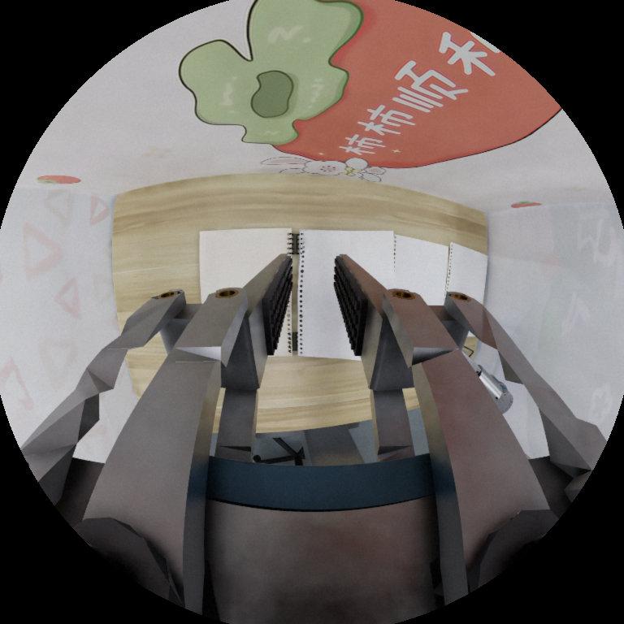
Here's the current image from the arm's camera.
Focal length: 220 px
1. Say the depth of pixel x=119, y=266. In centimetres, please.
35.6 cm
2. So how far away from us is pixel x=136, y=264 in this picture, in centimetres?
36.6 cm
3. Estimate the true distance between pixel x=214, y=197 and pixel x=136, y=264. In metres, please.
0.221 m
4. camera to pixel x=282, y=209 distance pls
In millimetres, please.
403 mm
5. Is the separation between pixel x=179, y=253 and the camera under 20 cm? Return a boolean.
False
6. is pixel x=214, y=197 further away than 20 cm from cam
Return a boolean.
True
